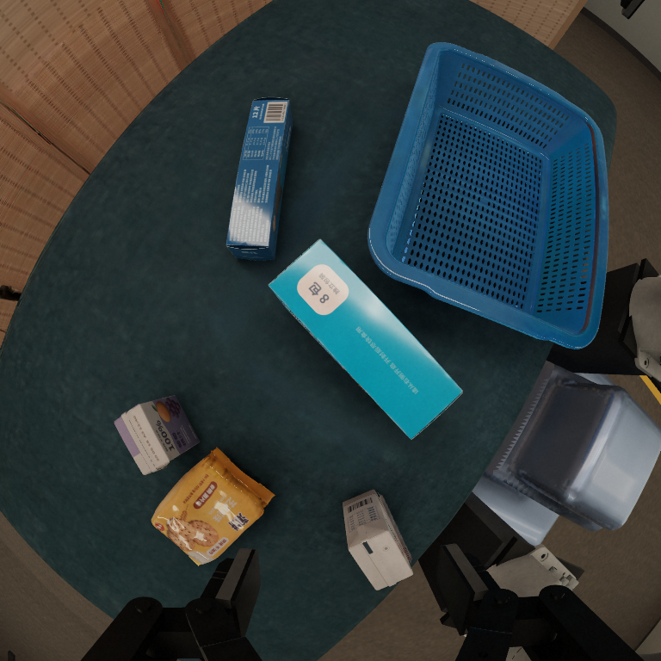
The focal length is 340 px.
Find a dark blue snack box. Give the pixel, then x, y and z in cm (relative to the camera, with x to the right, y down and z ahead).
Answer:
(263, 191), at (-7.3, -15.2, 34.1)

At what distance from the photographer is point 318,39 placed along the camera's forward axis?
418 mm

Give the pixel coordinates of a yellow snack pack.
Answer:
(227, 504)

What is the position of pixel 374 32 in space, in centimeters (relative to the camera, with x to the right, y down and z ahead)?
(7.7, -51.9, 42.1)

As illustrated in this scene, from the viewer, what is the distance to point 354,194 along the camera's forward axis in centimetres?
39.4

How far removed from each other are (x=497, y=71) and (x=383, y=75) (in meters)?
0.179

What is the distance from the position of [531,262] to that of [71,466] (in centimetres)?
70.7

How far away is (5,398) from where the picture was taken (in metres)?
0.367

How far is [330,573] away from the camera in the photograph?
14.08 inches

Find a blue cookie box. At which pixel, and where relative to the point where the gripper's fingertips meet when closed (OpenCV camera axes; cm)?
[384,342], offset (3.2, -9.0, 12.7)

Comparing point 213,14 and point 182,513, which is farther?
point 213,14

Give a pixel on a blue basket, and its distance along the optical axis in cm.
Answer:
[586,327], 28.2 cm

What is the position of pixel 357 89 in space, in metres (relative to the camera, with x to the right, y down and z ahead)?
(0.040, -0.355, 0.409)

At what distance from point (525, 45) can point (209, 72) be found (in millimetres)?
619

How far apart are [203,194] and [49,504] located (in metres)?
0.541

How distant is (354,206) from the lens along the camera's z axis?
15.48 inches

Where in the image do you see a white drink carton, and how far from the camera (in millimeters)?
(366, 518), 298 millimeters

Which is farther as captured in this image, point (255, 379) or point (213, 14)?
point (213, 14)

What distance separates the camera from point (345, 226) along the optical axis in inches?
15.39

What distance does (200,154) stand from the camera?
398 millimetres

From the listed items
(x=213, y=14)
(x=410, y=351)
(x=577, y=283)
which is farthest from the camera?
(x=213, y=14)

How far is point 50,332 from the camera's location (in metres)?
0.376
